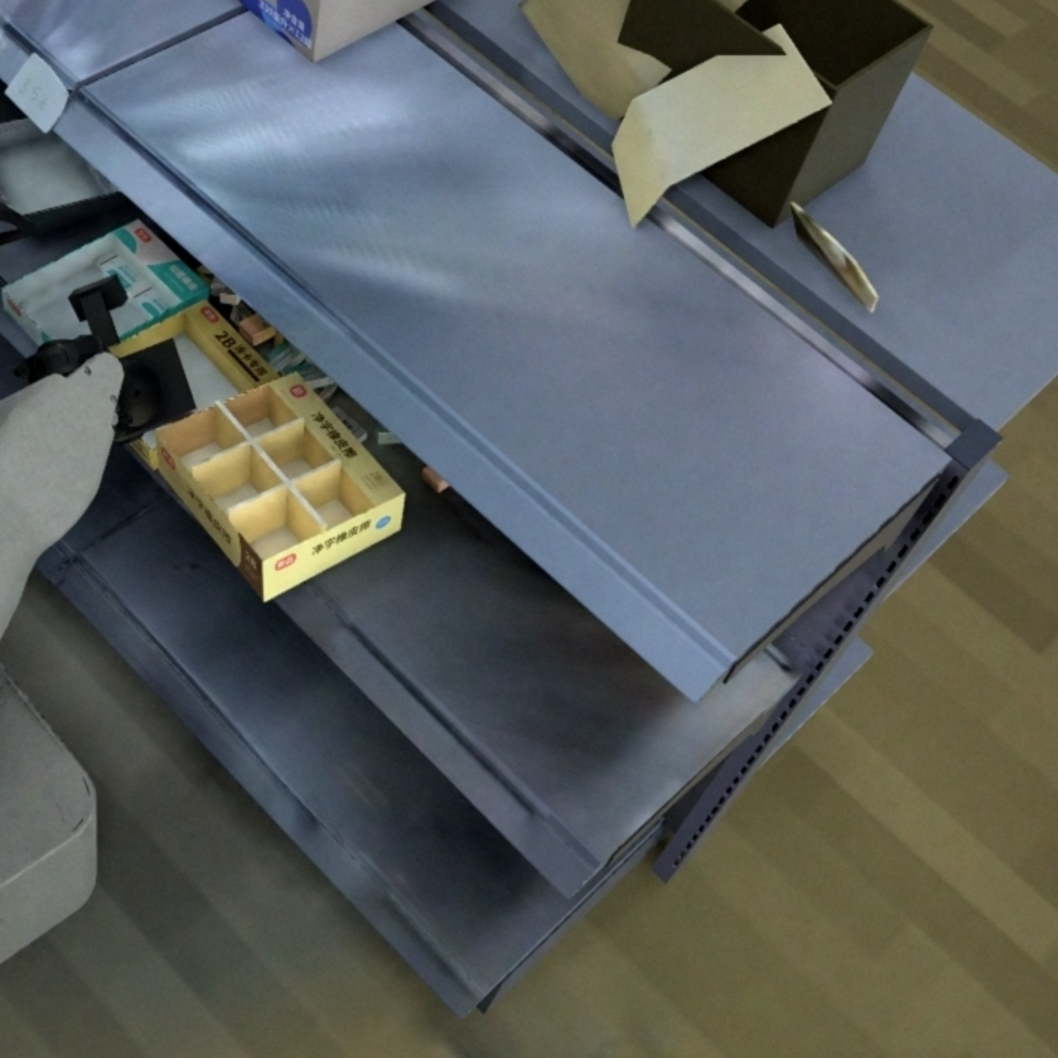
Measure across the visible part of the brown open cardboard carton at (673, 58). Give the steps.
Actual size: about 33.4 cm
Edge pixels: (519, 3), (879, 132)
Apparent size = sqrt((879 - 519)^2 + (132 - 3)^2) = 382 px
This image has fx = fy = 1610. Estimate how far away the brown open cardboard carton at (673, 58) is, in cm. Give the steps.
Distance = focal length * actual size / apparent size = 1610 * 33.4 / 382 = 140.8 cm
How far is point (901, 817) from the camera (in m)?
1.999
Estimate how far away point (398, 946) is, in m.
1.670
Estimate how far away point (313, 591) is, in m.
1.460
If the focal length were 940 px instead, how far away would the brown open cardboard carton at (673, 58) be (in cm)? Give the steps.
Distance = focal length * actual size / apparent size = 940 * 33.4 / 382 = 82.2 cm
